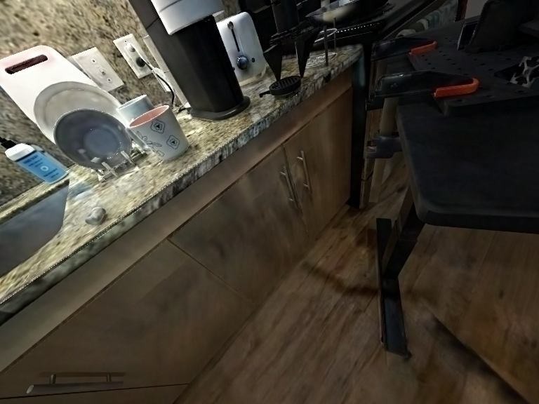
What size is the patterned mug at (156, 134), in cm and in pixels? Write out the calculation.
True span: about 12.7 cm
Opposite edges: (145, 113), (170, 159)
Span in the image = sqrt((170 - 145)^2 + (159 - 113)^2) = 52 px
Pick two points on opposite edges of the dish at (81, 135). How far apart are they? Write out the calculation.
True span: about 14.5 cm
Opposite edges: (83, 166), (101, 111)
Span in the image = sqrt((101 - 83)^2 + (166 - 111)^2) = 58 px
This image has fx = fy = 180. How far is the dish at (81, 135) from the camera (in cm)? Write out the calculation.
Depth = focal length * true span / span in the image = 180 * 14.5 / 58 = 45.0 cm
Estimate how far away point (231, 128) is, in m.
0.47
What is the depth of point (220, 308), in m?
0.69
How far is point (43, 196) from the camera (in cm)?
58.8
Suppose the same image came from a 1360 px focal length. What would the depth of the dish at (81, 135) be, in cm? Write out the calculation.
Depth = focal length * true span / span in the image = 1360 * 14.5 / 58 = 340.0 cm
